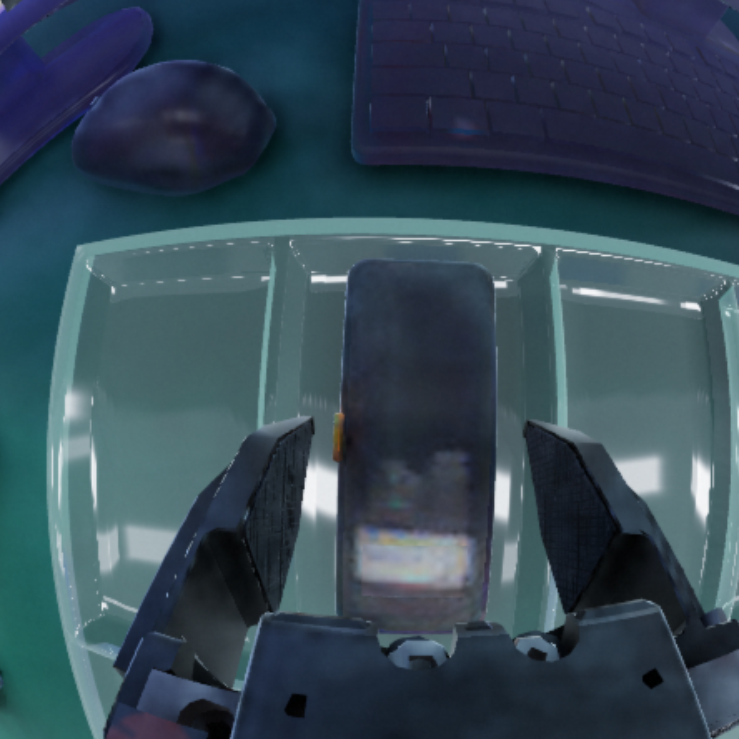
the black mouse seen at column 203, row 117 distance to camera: 12 cm
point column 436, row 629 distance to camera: 10 cm
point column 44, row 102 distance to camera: 16 cm
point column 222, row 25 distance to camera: 17 cm
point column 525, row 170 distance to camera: 14 cm
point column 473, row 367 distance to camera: 11 cm
